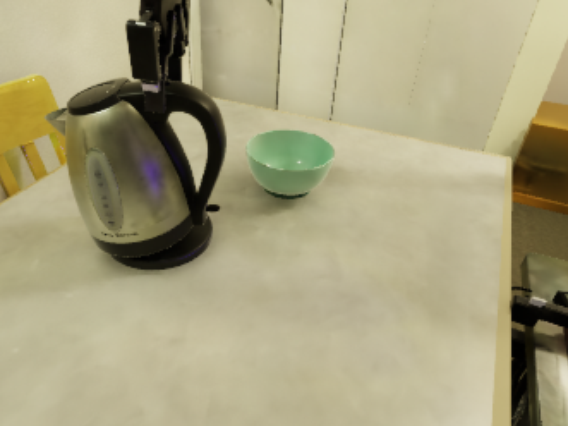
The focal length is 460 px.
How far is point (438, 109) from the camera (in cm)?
216.8
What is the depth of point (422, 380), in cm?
49.4
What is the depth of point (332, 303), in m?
0.583
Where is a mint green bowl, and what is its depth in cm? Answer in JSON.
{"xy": [289, 176], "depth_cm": 71.5}
